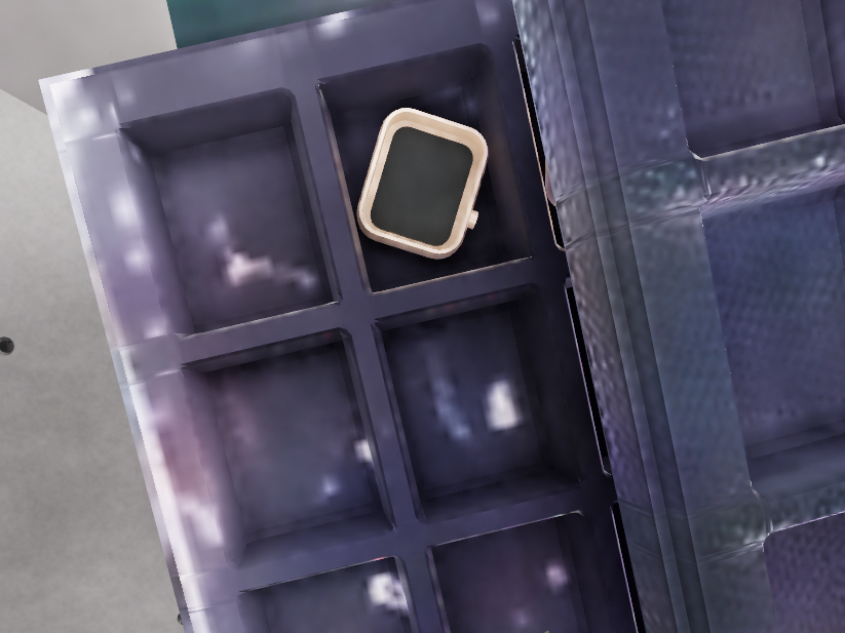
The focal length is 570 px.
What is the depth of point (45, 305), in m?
0.39
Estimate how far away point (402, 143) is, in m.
0.20
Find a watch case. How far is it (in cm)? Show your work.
Position in the image: (426, 207)
Edge pixels: (406, 250), (444, 119)
Apparent span = √((444 − 406)² + (250 − 119)²) = 136 px
True span ≈ 4.5 cm
Depth = focal length × true span ÷ apparent span = 570 × 4.5 ÷ 136 = 18.9 cm
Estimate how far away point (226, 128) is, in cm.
19.2
